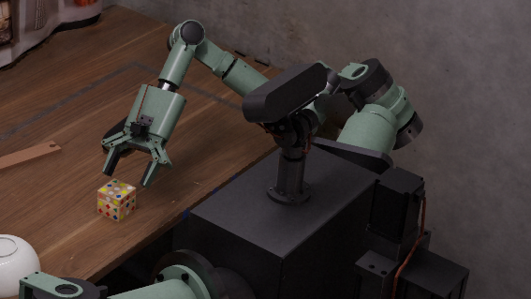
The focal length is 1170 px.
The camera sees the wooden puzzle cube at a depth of 236cm.
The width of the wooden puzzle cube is 8cm.
